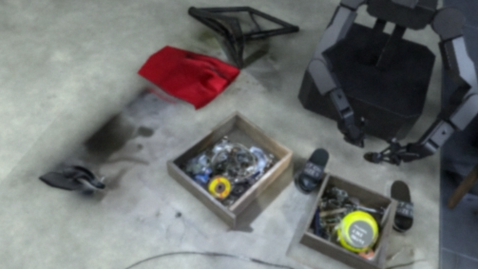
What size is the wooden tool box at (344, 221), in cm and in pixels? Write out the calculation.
Physical size ≈ 33.4 cm
Edge pixels: (312, 208), (388, 240)
Size in pixels = √((388 − 312)² + (240 − 208)²) = 82 px
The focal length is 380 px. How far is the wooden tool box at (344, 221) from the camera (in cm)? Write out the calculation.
Distance = focal length × physical size / size in pixels = 380 × 33.4 / 82 = 154.8 cm
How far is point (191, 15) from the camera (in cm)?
258.5
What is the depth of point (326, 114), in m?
2.065
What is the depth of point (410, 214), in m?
1.737
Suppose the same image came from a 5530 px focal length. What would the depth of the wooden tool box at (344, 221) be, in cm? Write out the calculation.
Distance = focal length × physical size / size in pixels = 5530 × 33.4 / 82 = 2252.5 cm
